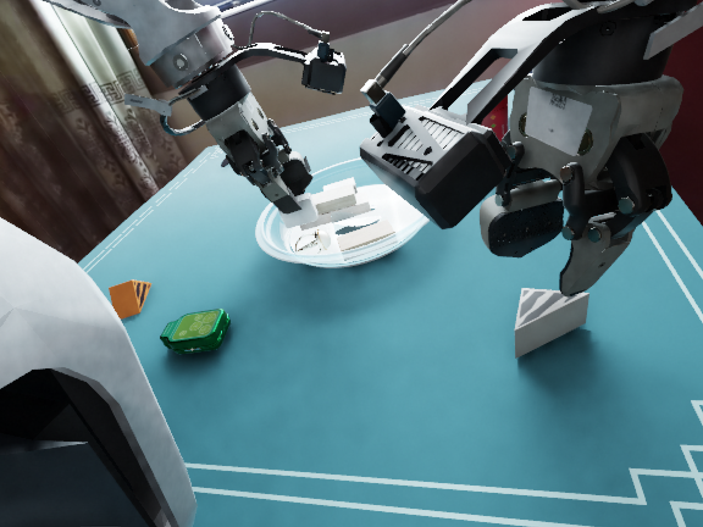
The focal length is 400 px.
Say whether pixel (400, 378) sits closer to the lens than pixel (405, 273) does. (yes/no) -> yes
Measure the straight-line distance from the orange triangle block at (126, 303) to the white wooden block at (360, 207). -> 29.9 cm
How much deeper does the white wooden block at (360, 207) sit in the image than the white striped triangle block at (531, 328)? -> 21.5 cm
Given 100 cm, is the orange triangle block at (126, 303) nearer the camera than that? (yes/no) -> yes
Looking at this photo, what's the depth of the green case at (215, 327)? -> 37.2 cm
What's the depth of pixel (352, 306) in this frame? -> 37.3 cm
